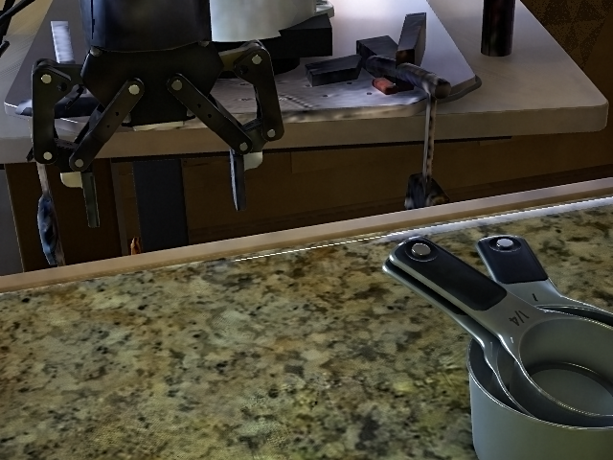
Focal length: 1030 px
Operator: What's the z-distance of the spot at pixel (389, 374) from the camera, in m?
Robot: 0.499
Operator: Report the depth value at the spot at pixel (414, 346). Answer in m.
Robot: 0.519
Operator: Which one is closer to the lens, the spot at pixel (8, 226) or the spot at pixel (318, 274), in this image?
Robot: spot at pixel (318, 274)
